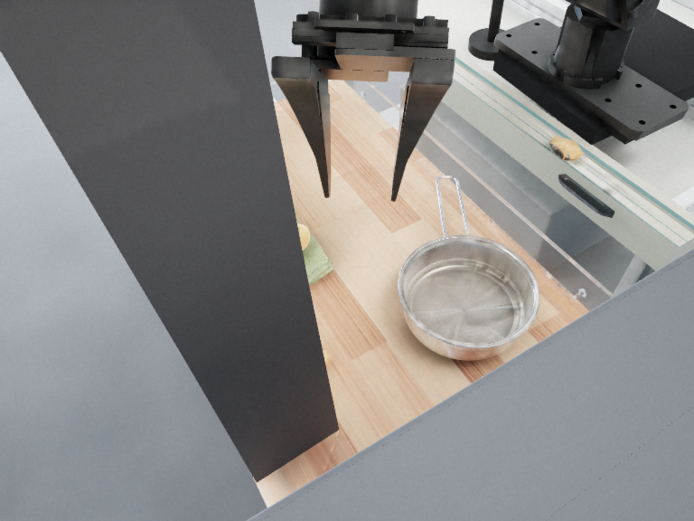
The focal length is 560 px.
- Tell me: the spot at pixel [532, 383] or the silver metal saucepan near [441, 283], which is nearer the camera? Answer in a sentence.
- The spot at pixel [532, 383] and the silver metal saucepan near [441, 283] differ in depth, and the closer of them is the spot at pixel [532, 383].
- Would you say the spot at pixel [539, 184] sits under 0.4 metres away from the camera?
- no
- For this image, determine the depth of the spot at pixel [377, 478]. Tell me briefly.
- The depth of the spot at pixel [377, 478] is 0.126 metres.
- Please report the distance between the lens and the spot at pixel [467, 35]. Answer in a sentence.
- Seen from the camera, the spot at pixel [467, 35] lies at a depth of 0.735 metres.
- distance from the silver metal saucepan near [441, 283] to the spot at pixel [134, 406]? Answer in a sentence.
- Going straight from the silver metal saucepan near [441, 283] to the spot at pixel [134, 406] covers 0.714 metres.
